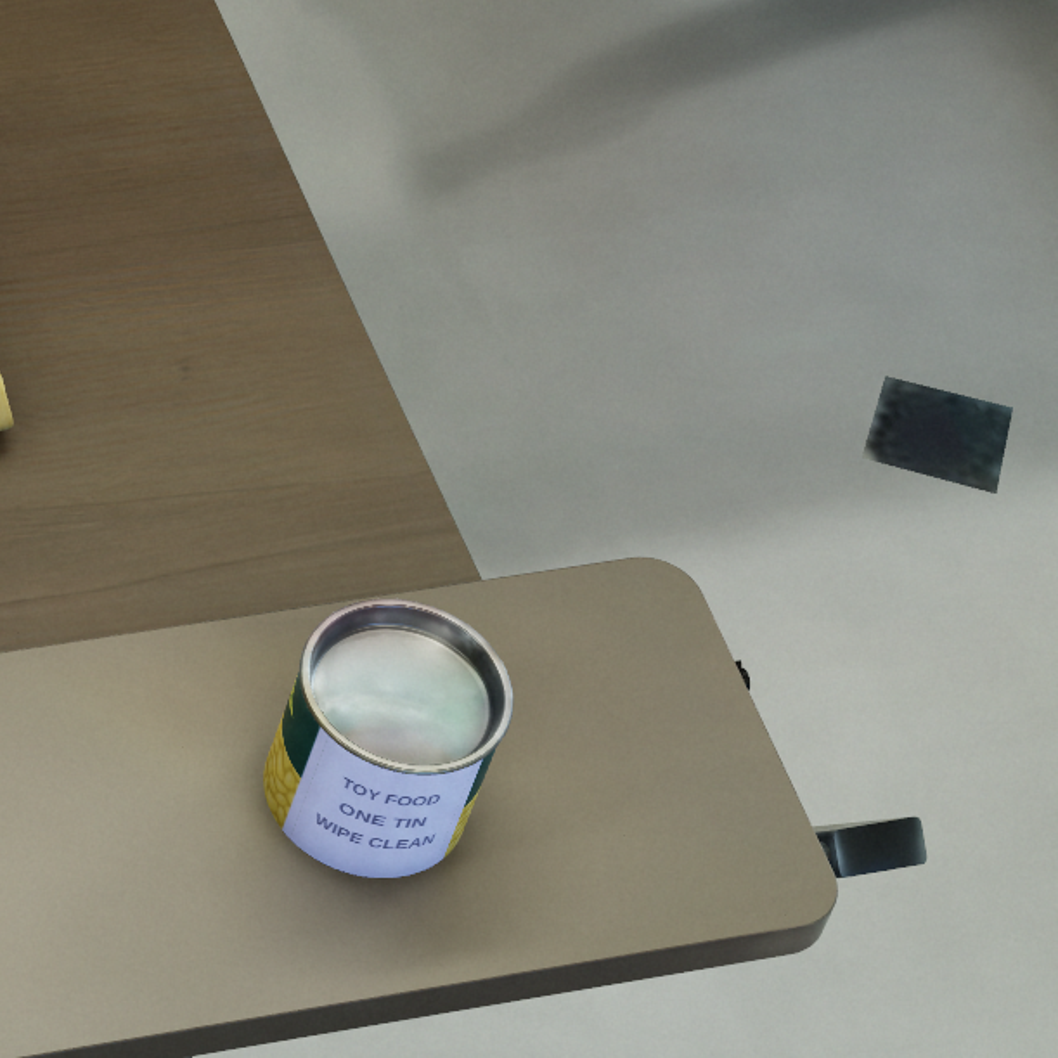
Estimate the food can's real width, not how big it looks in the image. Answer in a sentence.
Edge to edge, the food can spans 0.2 ft.
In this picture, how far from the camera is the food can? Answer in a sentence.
From the viewpoint of this photo, the food can is 8.5 ft away.
